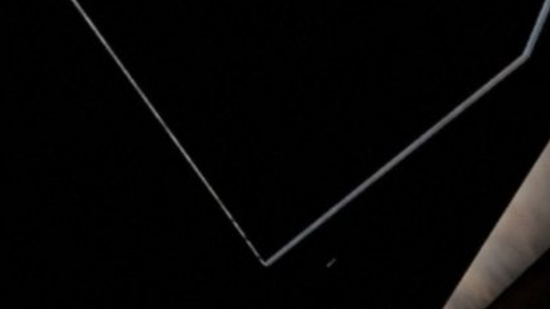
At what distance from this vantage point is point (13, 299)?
80 millimetres

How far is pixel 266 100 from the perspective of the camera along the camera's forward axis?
0.285 ft

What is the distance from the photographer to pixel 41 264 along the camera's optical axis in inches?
3.10

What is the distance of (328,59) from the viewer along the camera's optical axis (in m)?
0.09

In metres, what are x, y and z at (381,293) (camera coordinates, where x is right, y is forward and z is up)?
(0.070, 0.332, -0.094)

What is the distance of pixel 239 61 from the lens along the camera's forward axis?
2.94 inches

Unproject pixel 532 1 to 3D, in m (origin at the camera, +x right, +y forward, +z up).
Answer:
(0.074, 0.139, 0.046)

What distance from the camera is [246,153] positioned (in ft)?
0.32

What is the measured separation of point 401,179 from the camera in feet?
0.59

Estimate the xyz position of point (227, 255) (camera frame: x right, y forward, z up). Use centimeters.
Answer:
(-1.4, 12.6, -2.6)

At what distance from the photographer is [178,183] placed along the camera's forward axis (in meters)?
0.09

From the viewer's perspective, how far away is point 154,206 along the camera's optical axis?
88mm
